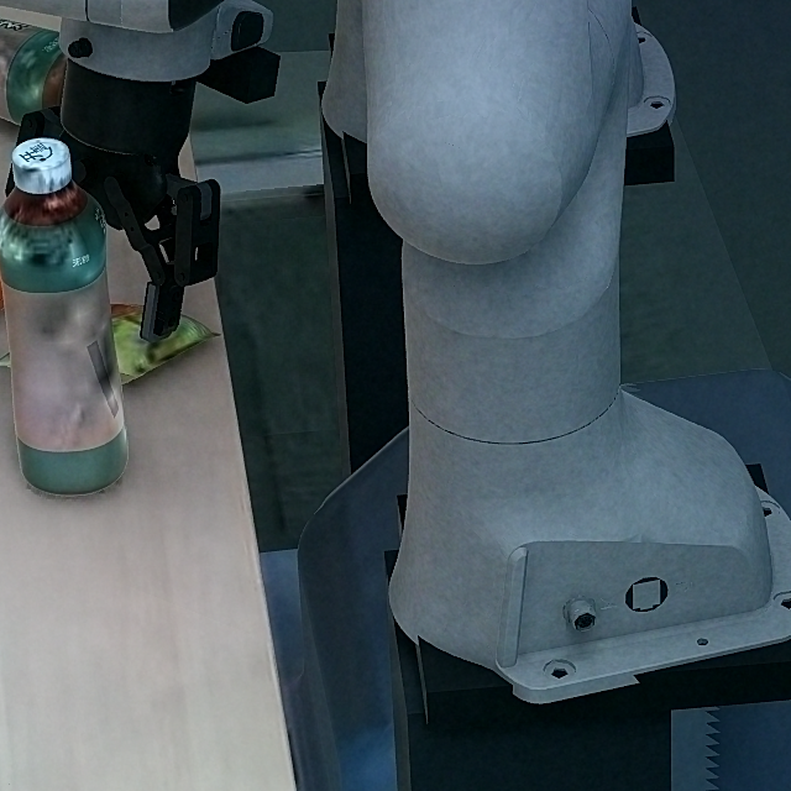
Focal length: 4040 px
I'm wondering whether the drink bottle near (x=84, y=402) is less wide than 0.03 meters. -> Nope.
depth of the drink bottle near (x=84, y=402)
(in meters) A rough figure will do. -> 2.3
